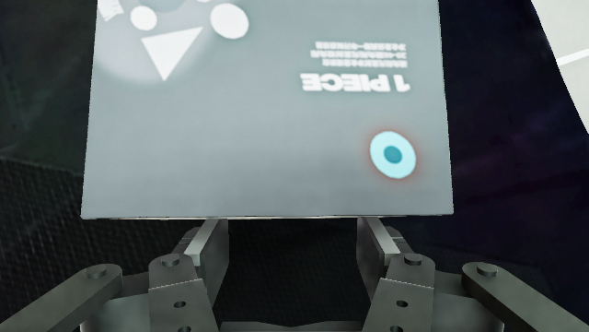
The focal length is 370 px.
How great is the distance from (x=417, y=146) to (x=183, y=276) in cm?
7.5

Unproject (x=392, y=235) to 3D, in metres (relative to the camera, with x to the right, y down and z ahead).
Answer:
(0.036, 0.025, 0.137)

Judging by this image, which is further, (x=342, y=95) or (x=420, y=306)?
(x=342, y=95)

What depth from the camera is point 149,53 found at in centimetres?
11.2

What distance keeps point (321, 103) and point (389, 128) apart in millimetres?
21

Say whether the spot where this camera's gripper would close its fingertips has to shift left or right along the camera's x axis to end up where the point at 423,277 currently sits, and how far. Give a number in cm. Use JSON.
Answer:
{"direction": "right", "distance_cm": 3.5}

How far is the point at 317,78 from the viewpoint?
0.111m

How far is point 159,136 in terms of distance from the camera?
4.27 inches

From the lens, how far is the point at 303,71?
0.366 ft

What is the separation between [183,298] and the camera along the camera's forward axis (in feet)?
0.265

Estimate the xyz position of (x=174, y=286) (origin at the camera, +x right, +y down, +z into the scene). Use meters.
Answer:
(-0.028, 0.028, 0.085)

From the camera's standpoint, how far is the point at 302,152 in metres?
0.108

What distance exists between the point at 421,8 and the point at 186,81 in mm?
75

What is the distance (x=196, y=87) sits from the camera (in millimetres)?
111

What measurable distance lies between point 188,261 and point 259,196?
0.028 metres

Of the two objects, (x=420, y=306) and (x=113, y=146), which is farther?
(x=113, y=146)

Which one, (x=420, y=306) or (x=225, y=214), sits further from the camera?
(x=225, y=214)

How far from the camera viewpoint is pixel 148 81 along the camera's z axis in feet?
0.364

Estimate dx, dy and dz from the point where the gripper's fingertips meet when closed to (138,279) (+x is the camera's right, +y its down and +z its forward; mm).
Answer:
(-44, 3, -42)

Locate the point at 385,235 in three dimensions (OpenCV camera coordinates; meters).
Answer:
(0.031, 0.024, 0.127)

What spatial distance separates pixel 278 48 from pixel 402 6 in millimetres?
40

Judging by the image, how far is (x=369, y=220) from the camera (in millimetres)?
140

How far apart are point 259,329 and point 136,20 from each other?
95 millimetres

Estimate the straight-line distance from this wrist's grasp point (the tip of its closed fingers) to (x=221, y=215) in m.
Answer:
0.051
